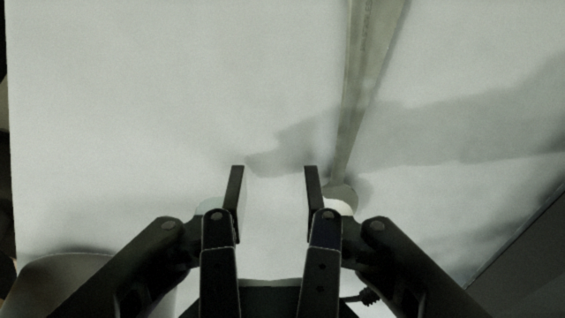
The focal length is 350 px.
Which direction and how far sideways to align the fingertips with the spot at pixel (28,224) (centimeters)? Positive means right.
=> -17.3
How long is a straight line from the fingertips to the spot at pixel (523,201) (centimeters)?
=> 16.2
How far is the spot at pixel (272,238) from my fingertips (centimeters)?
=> 9.3
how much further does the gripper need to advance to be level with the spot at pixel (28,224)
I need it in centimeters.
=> 3.1
